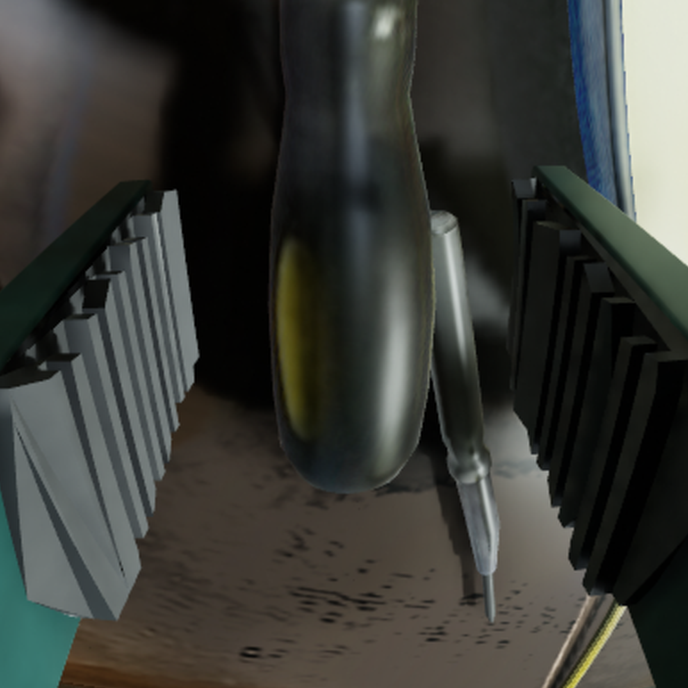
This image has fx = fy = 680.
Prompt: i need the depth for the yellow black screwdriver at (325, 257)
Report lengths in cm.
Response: Its depth is about 9.4 cm.

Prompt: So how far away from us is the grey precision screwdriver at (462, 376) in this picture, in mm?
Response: About 130 mm.

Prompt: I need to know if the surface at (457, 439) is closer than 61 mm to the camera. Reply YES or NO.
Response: NO

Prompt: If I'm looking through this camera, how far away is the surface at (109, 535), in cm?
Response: Close to 5.0 cm.

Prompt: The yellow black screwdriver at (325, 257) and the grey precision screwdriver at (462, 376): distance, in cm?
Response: Around 4.8 cm.

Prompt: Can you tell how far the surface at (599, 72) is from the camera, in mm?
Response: Around 79 mm.

